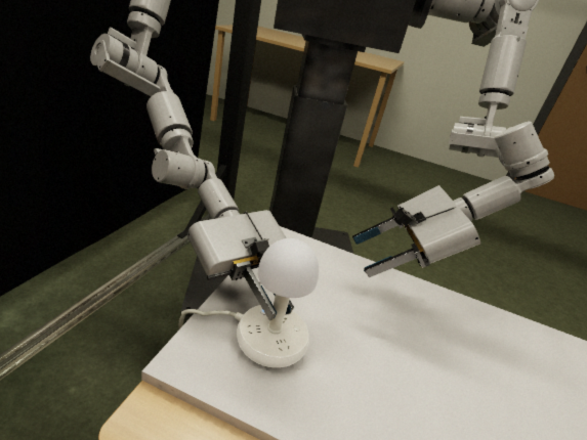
Query: Which is closest to the camera between pixel (466, 398) and pixel (422, 8)? Tell me briefly.
Result: Going with pixel (466, 398).
Query: What distance is the white table lamp at (282, 269) from the camera at? Round it. Tell me briefly.
Result: 0.53 meters, roughly.
Query: Quick one: pixel (190, 364) or pixel (304, 8), which is farther out from the camera? Answer in a sentence.
Result: Pixel (304, 8) is further away.
Query: Which one is less deep in the scene, pixel (318, 401) or pixel (412, 295)? Answer in a sentence.
Result: I'd say pixel (318, 401).
Query: In three-dimensional space, how far apart are the white table lamp at (282, 269) and pixel (422, 8)? Round it. Tell me briefly.
Result: Roughly 0.74 meters.
Query: Estimate depth: pixel (400, 311). Round it. Tell me briefly.
Result: Approximately 0.80 meters.
